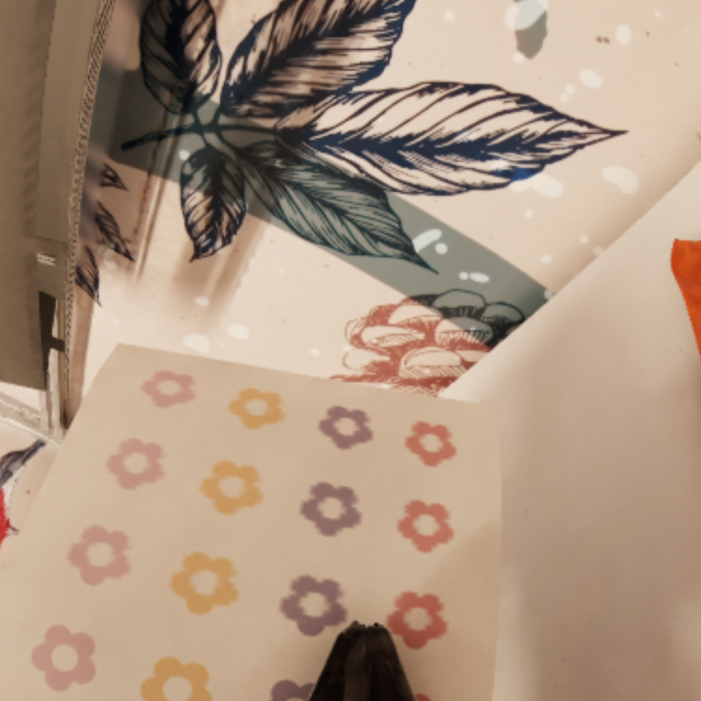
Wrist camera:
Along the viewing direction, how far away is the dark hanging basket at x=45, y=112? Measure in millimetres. 312
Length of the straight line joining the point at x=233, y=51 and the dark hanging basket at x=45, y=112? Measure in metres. 0.139
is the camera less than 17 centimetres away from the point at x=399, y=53 No
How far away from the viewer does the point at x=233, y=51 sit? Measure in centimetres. 32.9
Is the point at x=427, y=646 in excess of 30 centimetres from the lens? No
